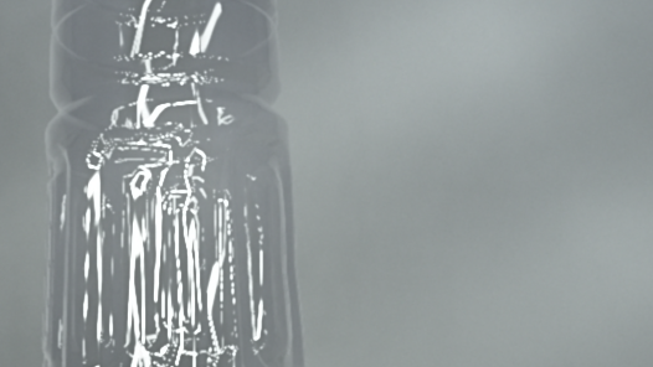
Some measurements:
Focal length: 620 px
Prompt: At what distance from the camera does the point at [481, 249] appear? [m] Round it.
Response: approximately 0.22 m

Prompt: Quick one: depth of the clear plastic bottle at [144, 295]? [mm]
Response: approximately 126 mm

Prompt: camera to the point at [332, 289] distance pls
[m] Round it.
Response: approximately 0.20 m

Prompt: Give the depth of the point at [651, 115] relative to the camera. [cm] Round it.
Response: approximately 24 cm

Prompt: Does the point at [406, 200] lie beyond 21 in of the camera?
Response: nope

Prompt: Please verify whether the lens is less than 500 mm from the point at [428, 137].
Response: yep

